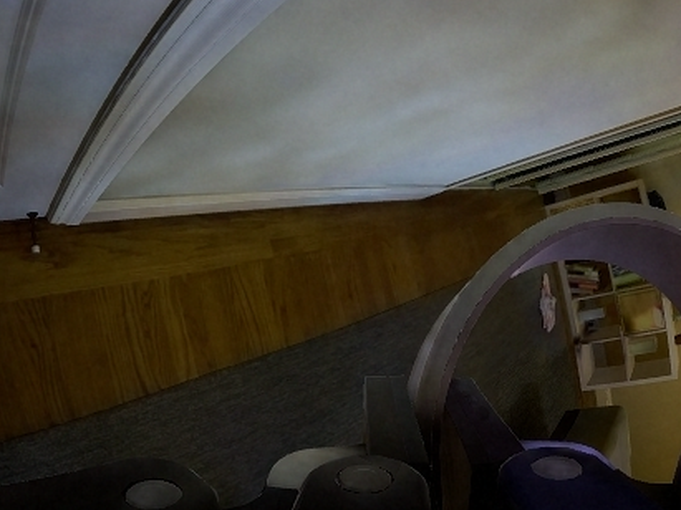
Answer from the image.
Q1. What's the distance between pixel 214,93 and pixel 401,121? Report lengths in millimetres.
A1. roughly 379 mm

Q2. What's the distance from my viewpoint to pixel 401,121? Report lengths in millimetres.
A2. Close to 748 mm.

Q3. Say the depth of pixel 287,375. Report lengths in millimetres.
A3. Looks like 1125 mm.

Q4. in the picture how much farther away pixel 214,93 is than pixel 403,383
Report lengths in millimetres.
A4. Something like 398 mm.

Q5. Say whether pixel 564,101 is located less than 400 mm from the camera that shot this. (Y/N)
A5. N

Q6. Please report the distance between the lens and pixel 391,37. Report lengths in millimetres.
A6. It's about 435 mm away.

